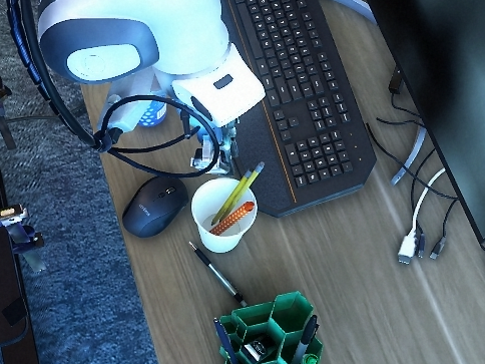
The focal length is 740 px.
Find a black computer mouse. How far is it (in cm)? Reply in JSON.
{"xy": [164, 195], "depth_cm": 108.2}
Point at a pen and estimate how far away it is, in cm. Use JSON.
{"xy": [216, 272], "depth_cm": 106.9}
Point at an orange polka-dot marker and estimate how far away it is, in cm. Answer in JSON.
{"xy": [245, 209], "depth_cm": 101.8}
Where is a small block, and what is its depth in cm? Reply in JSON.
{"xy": [256, 347], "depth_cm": 97.4}
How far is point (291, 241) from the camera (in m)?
1.120
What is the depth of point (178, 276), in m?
1.065
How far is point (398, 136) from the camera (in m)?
1.244
